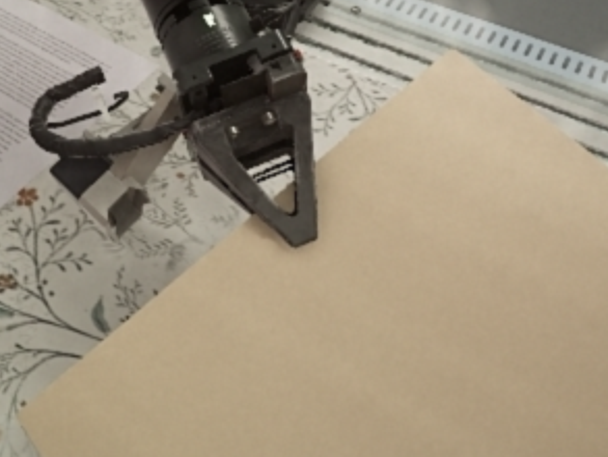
straight-line distance the beige folder at (544, 455) to the spot at pixel (366, 391): 8.0 cm
the spot at pixel (88, 374) camera distance: 38.4 cm
depth at the spot at pixel (156, 46): 66.7 cm
range to the spot at pixel (279, 264): 40.4 cm
the beige folder at (544, 455) range from camera: 37.2 cm
lens-to-spot at pixel (237, 40) distance: 42.1 cm
